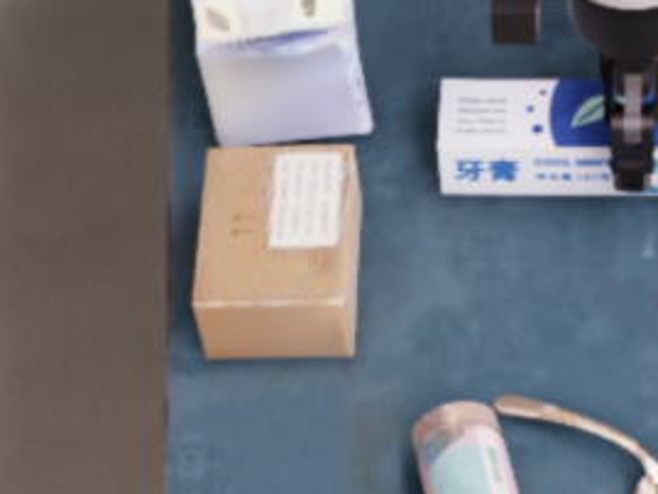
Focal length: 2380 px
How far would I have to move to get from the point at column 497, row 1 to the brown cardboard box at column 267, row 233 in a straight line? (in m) 0.20
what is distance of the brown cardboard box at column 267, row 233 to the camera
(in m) 1.40
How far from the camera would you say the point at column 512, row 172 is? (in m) 1.45
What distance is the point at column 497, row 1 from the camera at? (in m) 1.32
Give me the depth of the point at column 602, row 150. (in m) 1.43
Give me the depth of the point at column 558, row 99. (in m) 1.45
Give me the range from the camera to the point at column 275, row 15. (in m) 1.45
